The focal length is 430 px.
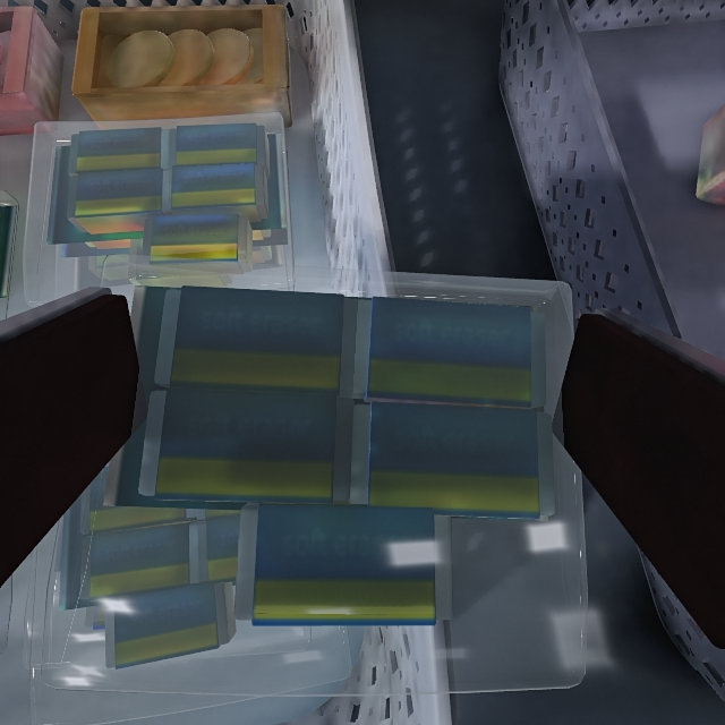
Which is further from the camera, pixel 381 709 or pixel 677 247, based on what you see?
pixel 677 247

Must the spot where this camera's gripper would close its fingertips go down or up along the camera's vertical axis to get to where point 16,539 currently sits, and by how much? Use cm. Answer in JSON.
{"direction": "down", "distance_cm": 1.9}

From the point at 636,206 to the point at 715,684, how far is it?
0.143 m

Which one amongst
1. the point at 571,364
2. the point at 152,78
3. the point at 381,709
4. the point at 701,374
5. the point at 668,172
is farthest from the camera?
the point at 668,172

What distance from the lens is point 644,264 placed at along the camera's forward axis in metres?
0.116

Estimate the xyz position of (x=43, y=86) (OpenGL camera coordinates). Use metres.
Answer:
(-0.144, 0.124, -0.192)

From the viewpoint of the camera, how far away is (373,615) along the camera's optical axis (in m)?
0.070

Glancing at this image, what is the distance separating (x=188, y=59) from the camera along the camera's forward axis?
0.190 metres

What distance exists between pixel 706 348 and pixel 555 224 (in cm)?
8.6

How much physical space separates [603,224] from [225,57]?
0.577 ft

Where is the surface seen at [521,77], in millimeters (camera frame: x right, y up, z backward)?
(69, 123, -183)

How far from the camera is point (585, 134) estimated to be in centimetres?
13.8

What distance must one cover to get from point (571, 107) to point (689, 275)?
0.102 metres

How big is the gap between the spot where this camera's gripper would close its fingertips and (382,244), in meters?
0.050

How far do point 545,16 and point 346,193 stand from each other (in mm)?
96

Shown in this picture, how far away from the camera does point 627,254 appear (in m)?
0.126

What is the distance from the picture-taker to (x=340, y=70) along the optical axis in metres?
0.144

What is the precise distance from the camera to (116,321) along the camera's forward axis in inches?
2.63

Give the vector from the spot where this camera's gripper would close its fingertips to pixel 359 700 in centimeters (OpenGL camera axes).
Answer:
(0.1, -10.5, -5.8)

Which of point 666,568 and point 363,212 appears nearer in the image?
point 666,568

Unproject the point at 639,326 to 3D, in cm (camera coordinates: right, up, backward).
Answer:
(4.1, 0.5, -6.3)

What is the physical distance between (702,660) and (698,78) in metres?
0.267

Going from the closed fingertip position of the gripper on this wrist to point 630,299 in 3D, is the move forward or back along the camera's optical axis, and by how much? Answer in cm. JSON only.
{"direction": "forward", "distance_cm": 5.3}

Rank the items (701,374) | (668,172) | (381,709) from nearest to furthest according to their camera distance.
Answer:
(701,374), (381,709), (668,172)

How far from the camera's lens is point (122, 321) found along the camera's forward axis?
0.226 feet

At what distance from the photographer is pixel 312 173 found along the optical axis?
199 millimetres

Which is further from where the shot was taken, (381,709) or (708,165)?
(708,165)
